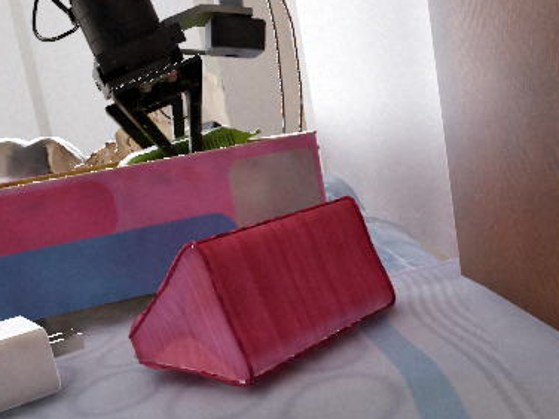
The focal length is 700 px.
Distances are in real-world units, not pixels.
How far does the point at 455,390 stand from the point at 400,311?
0.306 feet

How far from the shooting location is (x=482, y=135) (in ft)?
0.885

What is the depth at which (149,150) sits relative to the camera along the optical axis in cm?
52.5

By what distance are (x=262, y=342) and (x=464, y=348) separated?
67mm

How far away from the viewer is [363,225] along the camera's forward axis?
294mm

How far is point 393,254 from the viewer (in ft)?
1.319

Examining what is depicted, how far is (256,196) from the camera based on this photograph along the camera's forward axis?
0.393 metres

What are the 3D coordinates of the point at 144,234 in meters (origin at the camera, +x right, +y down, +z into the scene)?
(-0.073, 0.014, 0.377)

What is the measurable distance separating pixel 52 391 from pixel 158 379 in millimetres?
41

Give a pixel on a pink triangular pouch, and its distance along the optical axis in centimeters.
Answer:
[324,274], 26.6 centimeters

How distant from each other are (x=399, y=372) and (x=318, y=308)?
0.048 meters

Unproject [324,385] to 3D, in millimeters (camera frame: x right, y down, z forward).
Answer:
(14, 56, 217)

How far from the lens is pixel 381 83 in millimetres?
560

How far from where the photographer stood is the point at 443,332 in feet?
0.817

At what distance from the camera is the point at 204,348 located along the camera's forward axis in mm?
238
